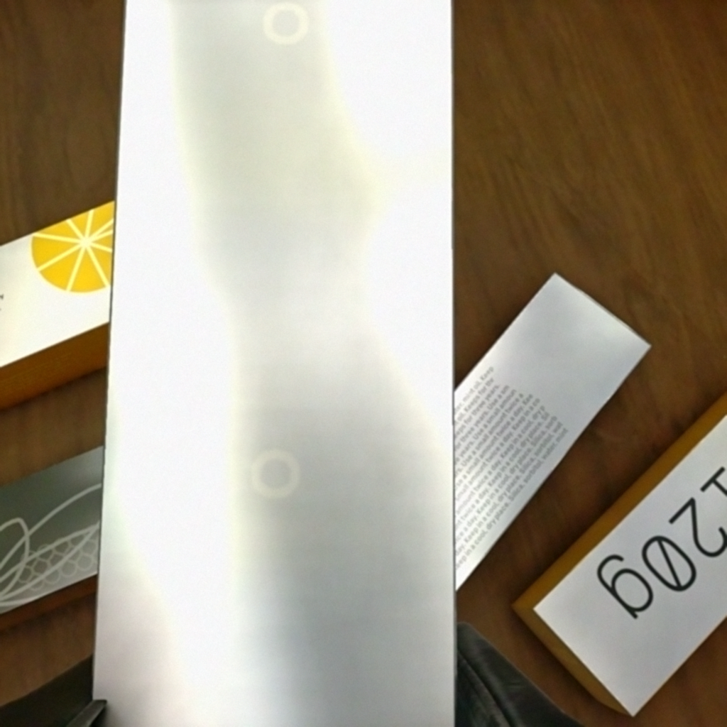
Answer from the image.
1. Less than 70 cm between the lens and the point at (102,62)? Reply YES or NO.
YES
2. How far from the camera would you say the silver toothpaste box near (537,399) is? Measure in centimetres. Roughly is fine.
about 28 cm
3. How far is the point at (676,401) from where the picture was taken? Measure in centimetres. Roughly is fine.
about 31 cm
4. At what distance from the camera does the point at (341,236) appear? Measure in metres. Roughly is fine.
about 0.08 m
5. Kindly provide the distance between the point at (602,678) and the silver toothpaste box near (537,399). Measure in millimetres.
about 90 mm
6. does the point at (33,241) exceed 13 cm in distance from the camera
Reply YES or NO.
YES
